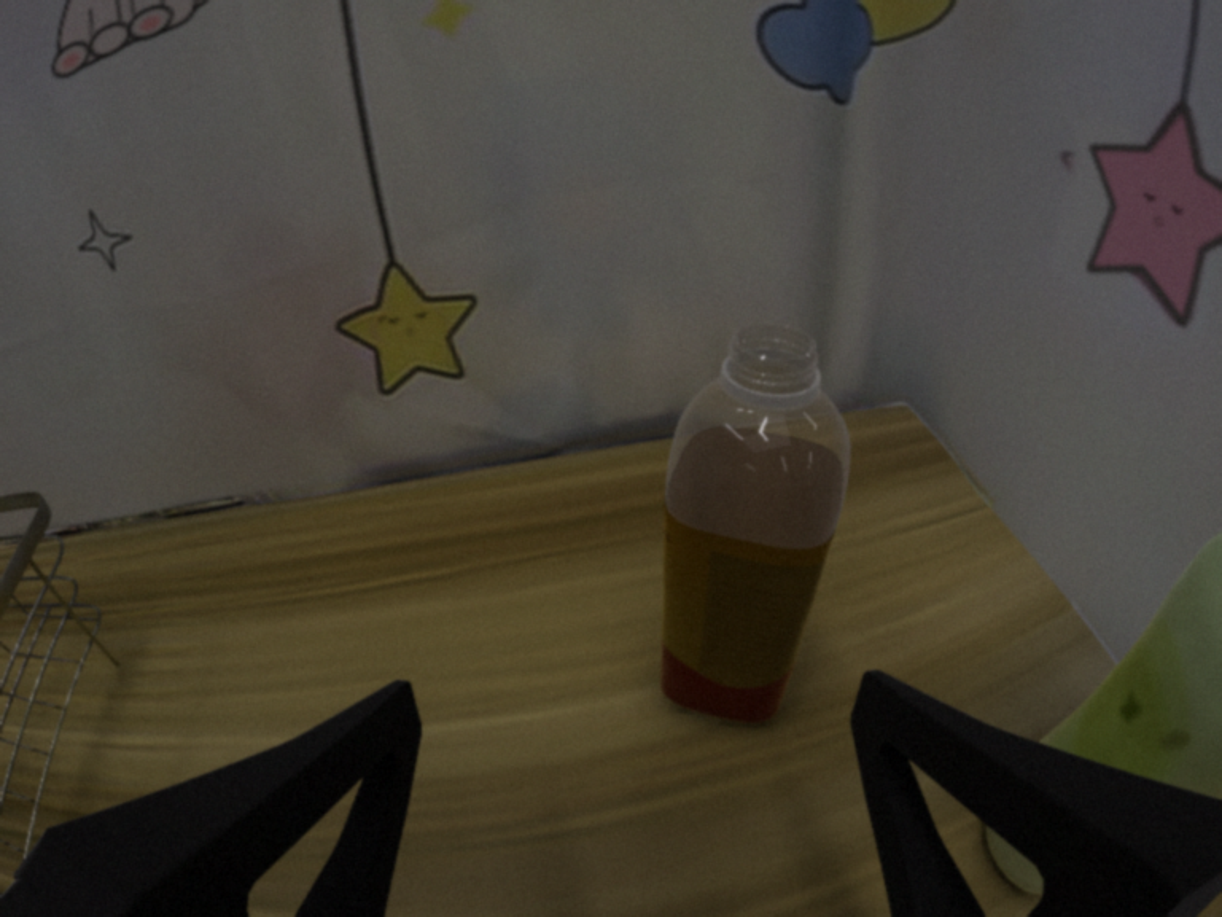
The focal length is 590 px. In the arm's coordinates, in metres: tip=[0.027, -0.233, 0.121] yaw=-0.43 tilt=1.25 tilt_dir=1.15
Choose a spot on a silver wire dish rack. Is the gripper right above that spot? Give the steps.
Silver wire dish rack: at (10, 586)
Spot straight below the gripper: (642, 867)
Gap right in the image ≈ -0.296 m
Gap up in the image ≈ 0.040 m
Image right, in the arm's axes = (cos(yaw), sin(yaw)) = (cos(-0.43), sin(-0.43)) = (0.909, -0.417)
Image up, in the arm's axes = (-sin(yaw), cos(yaw)) = (0.417, 0.909)
Move = gap right × image right + gap up × image up = -0.296 × (0.909, -0.417) + 0.040 × (0.417, 0.909) = (-0.252, 0.160) m
Target = tip + move = (0.027, -0.233) + (-0.252, 0.160) = (-0.225, -0.073) m
Distance to move = √((-0.252)² + 0.160²) = 0.299 m
Lined up (within 0.02 m)? 0.299 ≥ 0.02, so no
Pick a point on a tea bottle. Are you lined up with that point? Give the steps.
Tea bottle: at (732, 631)
Spot straight below the gripper: (642, 867)
Gap right in the image ≈ 0.034 m
Gap up in the image ≈ 0.066 m
Image right, in the arm's axes = (cos(yaw), sin(yaw)) = (cos(-0.43), sin(-0.43)) = (0.909, -0.417)
Image up, in the arm's axes = (-sin(yaw), cos(yaw)) = (0.417, 0.909)
Move = gap right × image right + gap up × image up = 0.034 × (0.909, -0.417) + 0.066 × (0.417, 0.909) = (0.058, 0.046) m
Target = tip + move = (0.027, -0.233) + (0.058, 0.046) = (0.085, -0.187) m
Distance to move = √(0.058² + 0.046²) = 0.074 m
Lined up (within 0.02 m)? 0.074 ≥ 0.02, so no
